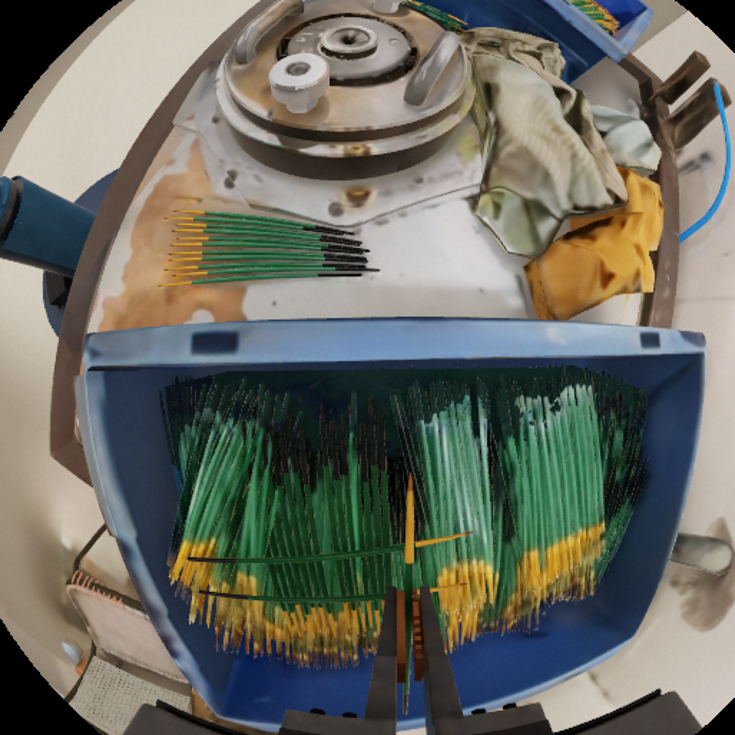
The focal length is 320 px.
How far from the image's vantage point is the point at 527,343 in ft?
0.437

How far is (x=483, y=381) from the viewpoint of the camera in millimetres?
187

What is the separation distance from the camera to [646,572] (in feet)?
0.559

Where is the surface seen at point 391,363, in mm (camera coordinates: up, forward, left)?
(4, 262, -20)

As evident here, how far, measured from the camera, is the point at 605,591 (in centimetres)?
21.5

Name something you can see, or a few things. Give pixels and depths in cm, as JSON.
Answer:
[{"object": "grey green cloth", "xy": [536, 161], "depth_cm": 21.1}]

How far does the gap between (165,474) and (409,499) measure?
0.187 metres

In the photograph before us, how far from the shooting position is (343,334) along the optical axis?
13.0 cm

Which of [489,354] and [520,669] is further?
[520,669]

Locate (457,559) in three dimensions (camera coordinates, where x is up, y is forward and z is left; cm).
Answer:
(-12.6, 17.8, -5.7)

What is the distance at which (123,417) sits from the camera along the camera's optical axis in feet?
0.502

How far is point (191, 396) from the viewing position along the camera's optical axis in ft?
0.625

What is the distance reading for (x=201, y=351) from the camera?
0.413ft

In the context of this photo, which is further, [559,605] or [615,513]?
[559,605]

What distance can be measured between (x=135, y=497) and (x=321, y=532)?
0.125m

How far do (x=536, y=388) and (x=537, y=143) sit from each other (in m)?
0.213

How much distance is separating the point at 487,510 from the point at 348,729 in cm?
15.6

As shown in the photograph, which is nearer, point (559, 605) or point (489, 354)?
point (489, 354)
